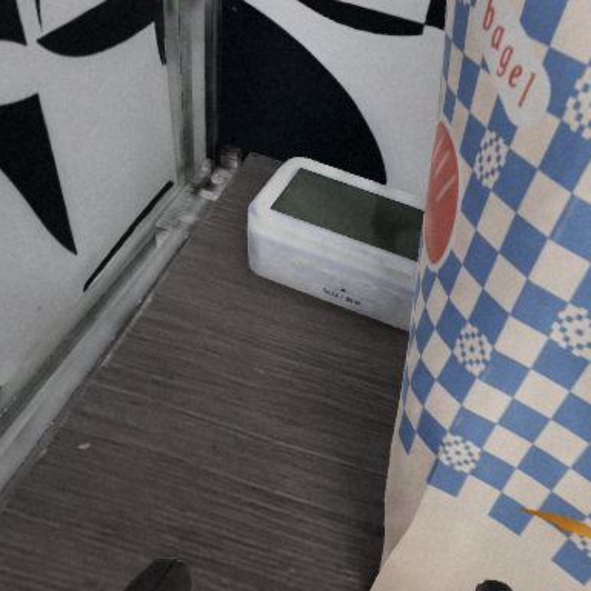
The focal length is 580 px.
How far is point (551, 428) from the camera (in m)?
0.157
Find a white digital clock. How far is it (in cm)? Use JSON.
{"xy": [363, 225], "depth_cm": 34.2}
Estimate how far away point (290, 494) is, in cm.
26.9
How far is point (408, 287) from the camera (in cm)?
32.5
